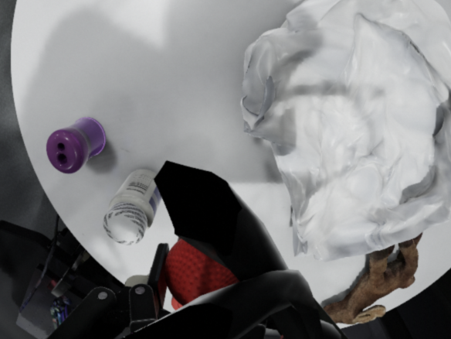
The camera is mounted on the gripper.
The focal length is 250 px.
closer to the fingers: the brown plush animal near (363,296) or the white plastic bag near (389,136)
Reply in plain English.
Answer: Out of the brown plush animal and the white plastic bag, the TCP is closer to the white plastic bag.
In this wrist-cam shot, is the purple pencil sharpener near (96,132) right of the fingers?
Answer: No.
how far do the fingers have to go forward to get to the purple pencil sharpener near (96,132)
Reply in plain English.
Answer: For the fingertips to be even with the purple pencil sharpener near (96,132), the arm must advance 0.116 m.
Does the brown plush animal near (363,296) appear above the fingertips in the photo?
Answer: No.
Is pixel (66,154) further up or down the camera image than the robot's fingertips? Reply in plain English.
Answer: Pixel (66,154) is further up in the camera image.
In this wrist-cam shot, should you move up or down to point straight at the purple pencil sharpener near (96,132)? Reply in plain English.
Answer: To point straight at the purple pencil sharpener near (96,132), the robot's hand shifts in its camera picture up.
